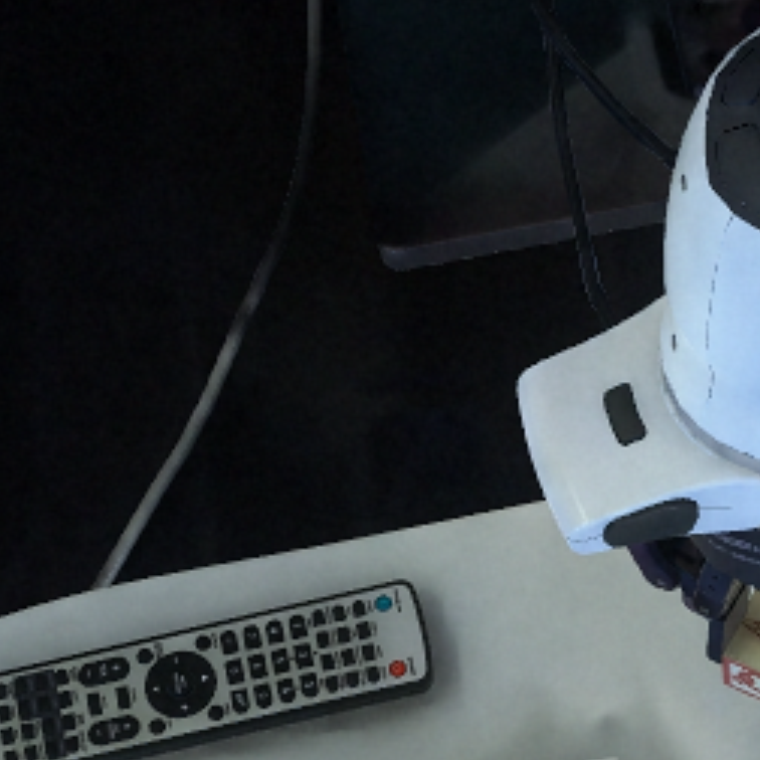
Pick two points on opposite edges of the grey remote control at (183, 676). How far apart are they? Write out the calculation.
Physical size: about 5.2 cm
Edge pixels: (172, 630), (199, 744)
Size in pixels = sqrt((199 - 172)^2 + (744 - 630)^2) = 117 px
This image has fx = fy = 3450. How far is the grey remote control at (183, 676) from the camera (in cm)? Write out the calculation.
Distance from the camera = focal length * physical size / size in pixels = 3450 * 5.2 / 117 = 153.3 cm
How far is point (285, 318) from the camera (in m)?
2.407
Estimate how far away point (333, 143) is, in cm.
246.8
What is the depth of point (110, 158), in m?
2.476
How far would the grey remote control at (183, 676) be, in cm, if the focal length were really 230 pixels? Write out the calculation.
Distance from the camera = focal length * physical size / size in pixels = 230 * 5.2 / 117 = 10.2 cm
